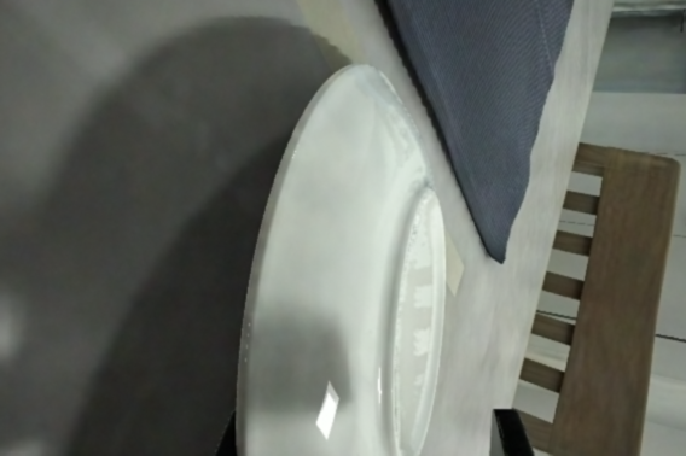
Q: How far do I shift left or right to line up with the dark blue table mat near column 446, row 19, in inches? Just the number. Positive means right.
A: 1.4
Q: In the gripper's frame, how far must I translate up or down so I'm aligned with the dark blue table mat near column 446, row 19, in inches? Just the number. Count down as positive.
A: -4.6
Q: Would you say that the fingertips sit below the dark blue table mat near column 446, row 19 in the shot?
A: yes
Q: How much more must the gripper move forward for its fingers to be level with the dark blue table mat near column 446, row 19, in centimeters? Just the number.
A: 19.6
